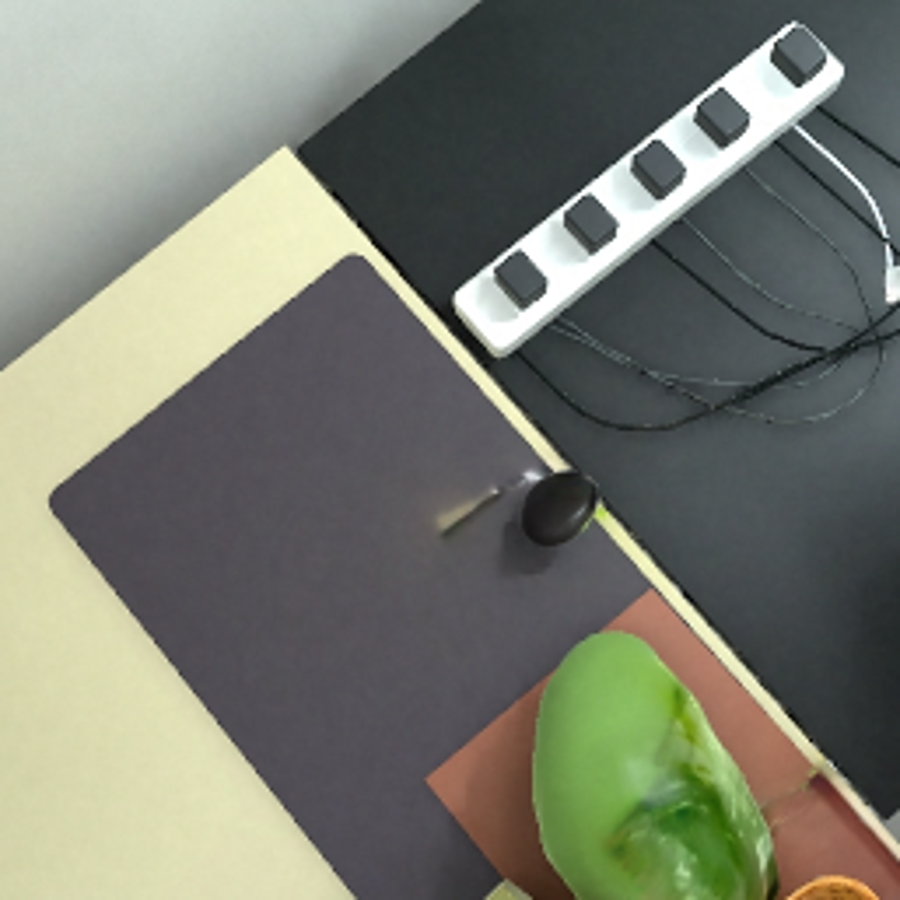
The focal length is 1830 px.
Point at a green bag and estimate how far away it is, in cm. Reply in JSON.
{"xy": [628, 810], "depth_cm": 113.3}
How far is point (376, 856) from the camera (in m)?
1.269
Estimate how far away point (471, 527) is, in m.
1.310
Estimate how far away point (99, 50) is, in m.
1.220
